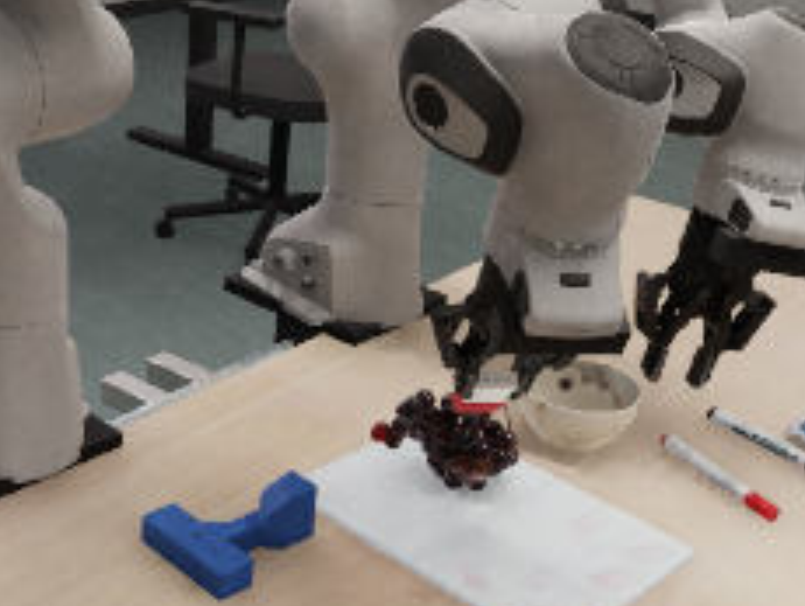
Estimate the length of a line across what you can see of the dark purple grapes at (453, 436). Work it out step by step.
Physical size ~ 10.7 cm
Opposite edges: (402, 403), (503, 469)
Size in the image = sqrt((503 - 402)**2 + (469 - 403)**2) = 121 px
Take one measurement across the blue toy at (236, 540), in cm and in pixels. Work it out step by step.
Physical size ~ 12.7 cm
Opposite edges: (168, 560), (314, 518)
Size in the image = sqrt((314 - 168)**2 + (560 - 518)**2) = 152 px
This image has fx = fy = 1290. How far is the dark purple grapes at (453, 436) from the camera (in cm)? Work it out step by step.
Depth = focal length * physical size / size in the image = 1290 * 10.7 / 121 = 114.1 cm
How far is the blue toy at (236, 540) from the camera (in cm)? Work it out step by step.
Depth = focal length * physical size / size in the image = 1290 * 12.7 / 152 = 107.8 cm
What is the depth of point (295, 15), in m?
1.287
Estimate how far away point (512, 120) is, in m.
0.806
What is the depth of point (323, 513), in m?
1.106
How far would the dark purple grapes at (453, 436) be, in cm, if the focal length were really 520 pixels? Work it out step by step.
Depth = focal length * physical size / size in the image = 520 * 10.7 / 121 = 46.0 cm
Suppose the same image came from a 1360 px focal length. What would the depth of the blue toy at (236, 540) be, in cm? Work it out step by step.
Depth = focal length * physical size / size in the image = 1360 * 12.7 / 152 = 113.6 cm
